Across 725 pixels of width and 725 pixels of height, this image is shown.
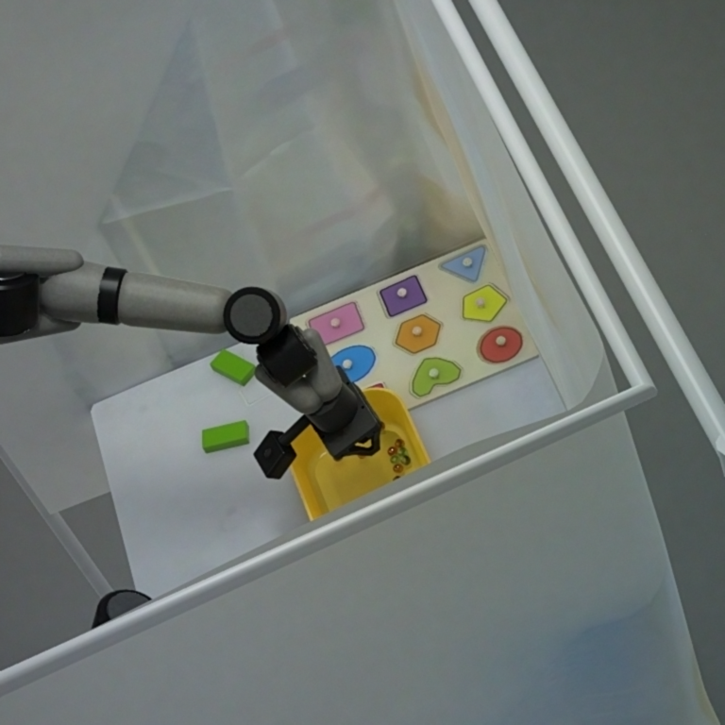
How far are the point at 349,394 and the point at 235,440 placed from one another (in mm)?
274

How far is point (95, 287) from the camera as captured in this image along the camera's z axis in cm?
232.7

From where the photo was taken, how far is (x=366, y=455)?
248.8 cm

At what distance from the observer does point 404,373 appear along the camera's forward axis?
2.625 meters

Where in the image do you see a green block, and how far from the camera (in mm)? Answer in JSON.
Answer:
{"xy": [226, 368], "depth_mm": 2701}

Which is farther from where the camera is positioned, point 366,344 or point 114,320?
point 366,344

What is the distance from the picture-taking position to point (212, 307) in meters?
2.320

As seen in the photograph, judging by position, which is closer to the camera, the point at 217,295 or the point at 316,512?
the point at 217,295

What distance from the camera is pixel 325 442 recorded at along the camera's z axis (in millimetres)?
2410

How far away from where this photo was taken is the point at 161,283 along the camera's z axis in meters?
2.331

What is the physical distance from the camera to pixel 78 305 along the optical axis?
233.1 centimetres

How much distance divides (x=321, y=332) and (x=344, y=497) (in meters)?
0.261

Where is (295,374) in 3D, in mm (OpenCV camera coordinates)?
(-74, 13, 2346)

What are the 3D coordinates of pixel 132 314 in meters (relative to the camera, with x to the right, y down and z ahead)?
(-0.254, -0.053, 2.330)

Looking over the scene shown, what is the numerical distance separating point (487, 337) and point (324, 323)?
224 millimetres

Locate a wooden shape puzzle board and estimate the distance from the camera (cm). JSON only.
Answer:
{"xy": [440, 285], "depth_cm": 269.7}

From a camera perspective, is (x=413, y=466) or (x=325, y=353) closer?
(x=325, y=353)

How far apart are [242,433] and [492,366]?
322 millimetres

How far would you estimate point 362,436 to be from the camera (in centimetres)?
239.4
